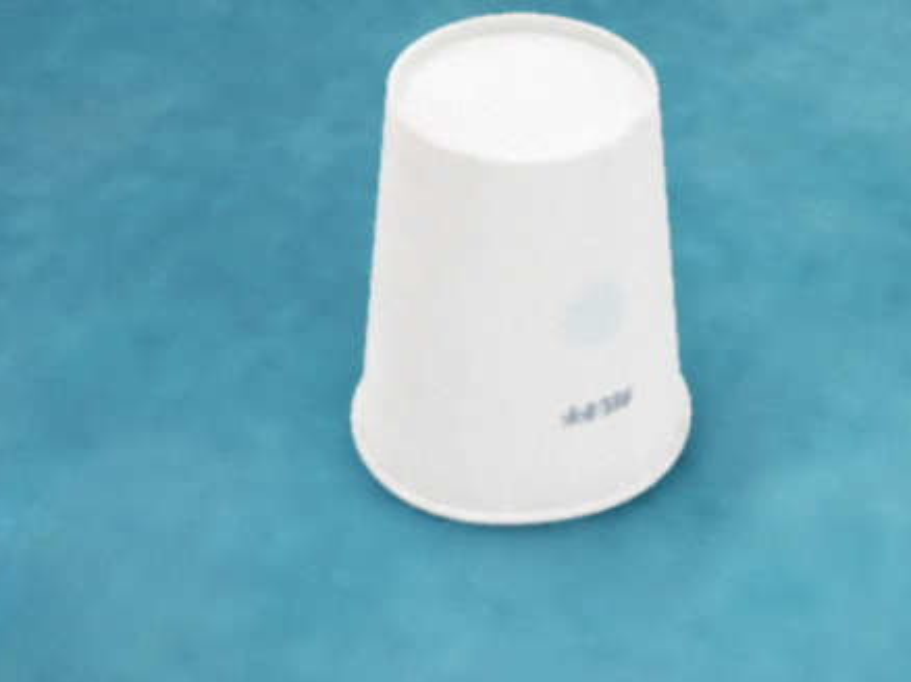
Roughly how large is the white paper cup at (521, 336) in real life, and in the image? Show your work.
Real size ≈ 10.3 cm
Opposite edges: (521, 15), (521, 523)
Size in pixels = 523 − 15 = 508 px
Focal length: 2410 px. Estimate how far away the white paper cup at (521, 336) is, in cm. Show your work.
Distance = focal length × real size ÷ size in pixels = 2410 × 10.3 ÷ 508 = 48.9 cm
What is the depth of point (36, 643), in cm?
46.5
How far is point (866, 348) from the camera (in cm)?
54.2
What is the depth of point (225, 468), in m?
0.504
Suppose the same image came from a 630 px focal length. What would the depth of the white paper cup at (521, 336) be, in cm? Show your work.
Distance = focal length × real size ÷ size in pixels = 630 × 10.3 ÷ 508 = 12.8 cm
